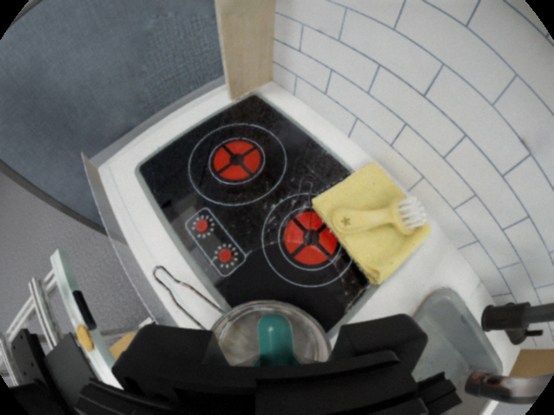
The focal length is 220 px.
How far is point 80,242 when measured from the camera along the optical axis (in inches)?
31.42

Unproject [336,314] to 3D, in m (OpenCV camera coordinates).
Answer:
(0.053, 0.095, 0.178)

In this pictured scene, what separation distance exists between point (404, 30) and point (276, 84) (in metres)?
0.21

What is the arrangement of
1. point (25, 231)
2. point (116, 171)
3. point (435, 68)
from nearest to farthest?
point (435, 68)
point (116, 171)
point (25, 231)

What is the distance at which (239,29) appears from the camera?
0.19 m

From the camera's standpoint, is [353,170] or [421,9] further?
[353,170]

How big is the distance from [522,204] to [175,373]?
250 millimetres

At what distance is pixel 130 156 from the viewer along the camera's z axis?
9.37 inches

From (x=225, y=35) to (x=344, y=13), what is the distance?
0.410ft

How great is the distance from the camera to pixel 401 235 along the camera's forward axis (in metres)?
0.20

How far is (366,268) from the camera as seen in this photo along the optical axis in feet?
0.63

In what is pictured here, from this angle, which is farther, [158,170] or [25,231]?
[25,231]

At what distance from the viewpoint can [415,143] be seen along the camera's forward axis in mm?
185

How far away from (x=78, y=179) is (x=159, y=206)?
0.789ft

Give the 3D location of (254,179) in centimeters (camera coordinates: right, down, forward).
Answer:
(-2.3, -2.9, 22.6)

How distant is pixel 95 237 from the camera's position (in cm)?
81.6

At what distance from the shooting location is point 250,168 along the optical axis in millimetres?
231
